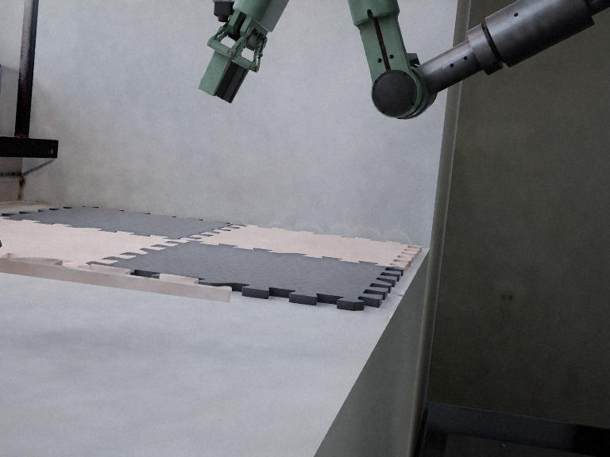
* **the pink foam tile at <272, 240> distance from viewpoint:** 1.2 m
* **Euclidean distance the spot at pixel <534, 423> to the gray foam tile at <245, 268>:** 1.4 m
* **range to the gray foam tile at <245, 268>:** 1.0 m
* **estimated 3D distance, the pink foam edge strip at <185, 283> to the pink foam tile at <272, 240>:** 0.7 m
* **the pink foam edge strip at <185, 283> z distance from camera:** 0.6 m
* **Euclidean distance the spot at pixel <512, 295> to the spot at pixel <564, 154>:** 0.4 m
* **measured distance the spot at pixel <507, 91> to the spot at pixel <391, 42>:** 1.0 m
